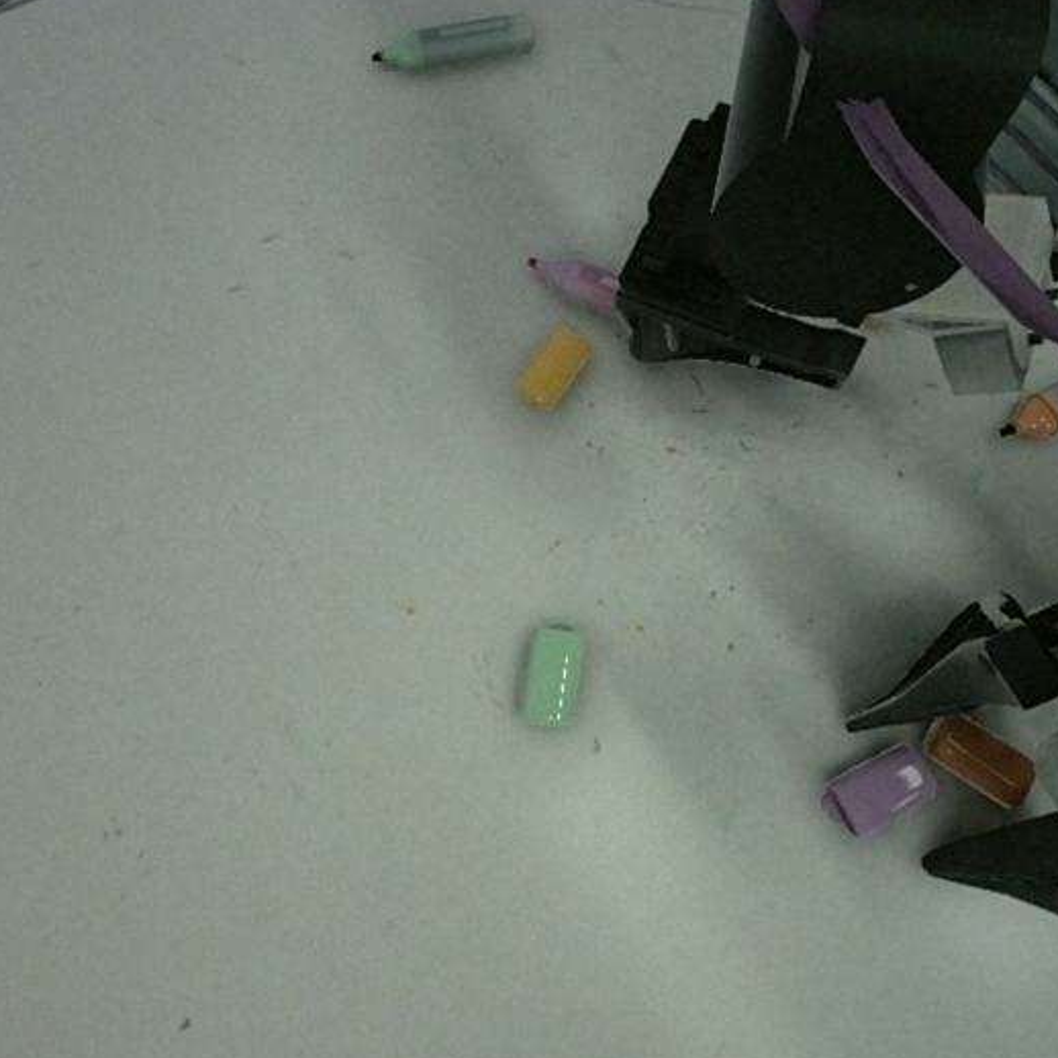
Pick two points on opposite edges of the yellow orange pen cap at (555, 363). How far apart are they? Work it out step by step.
True size ≈ 4.3 cm
Edges: (529, 400), (575, 335)
Apparent size = sqrt((575 - 529)^2 + (400 - 335)^2) = 80 px
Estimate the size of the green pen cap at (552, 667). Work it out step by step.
True size ≈ 4.8 cm
Edges: (543, 724), (560, 623)
Apparent size = sqrt((560 - 543)^2 + (724 - 623)^2) = 102 px
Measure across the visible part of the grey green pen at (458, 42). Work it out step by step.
True size ≈ 10.4 cm
Edges: (372, 57), (534, 29)
Apparent size = sqrt((534 - 372)^2 + (57 - 29)^2) = 164 px
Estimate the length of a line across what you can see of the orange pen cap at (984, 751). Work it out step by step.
True size ≈ 2.3 cm
Edges: (966, 781), (995, 735)
Apparent size = sqrt((995 - 966)^2 + (781 - 735)^2) = 54 px
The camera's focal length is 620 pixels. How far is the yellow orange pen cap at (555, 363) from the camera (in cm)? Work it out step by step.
Depth = focal length * true size / apparent size = 620 * 4.3 / 80 = 33.3 cm
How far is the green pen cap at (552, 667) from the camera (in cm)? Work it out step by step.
Depth = focal length * true size / apparent size = 620 * 4.8 / 102 = 29.2 cm
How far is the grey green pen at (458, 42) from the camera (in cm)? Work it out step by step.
Depth = focal length * true size / apparent size = 620 * 10.4 / 164 = 39.3 cm
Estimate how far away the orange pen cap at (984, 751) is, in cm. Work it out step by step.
Depth = focal length * true size / apparent size = 620 * 2.3 / 54 = 26.4 cm
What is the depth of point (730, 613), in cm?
29.9
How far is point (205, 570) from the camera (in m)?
0.307
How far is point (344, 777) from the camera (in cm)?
27.9
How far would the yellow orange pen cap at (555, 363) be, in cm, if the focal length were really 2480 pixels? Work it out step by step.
Depth = focal length * true size / apparent size = 2480 * 4.3 / 80 = 133.3 cm
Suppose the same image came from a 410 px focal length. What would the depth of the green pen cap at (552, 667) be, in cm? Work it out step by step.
Depth = focal length * true size / apparent size = 410 * 4.8 / 102 = 19.3 cm
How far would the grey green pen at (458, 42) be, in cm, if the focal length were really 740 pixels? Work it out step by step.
Depth = focal length * true size / apparent size = 740 * 10.4 / 164 = 46.9 cm
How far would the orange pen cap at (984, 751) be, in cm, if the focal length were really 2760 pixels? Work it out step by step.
Depth = focal length * true size / apparent size = 2760 * 2.3 / 54 = 117.6 cm
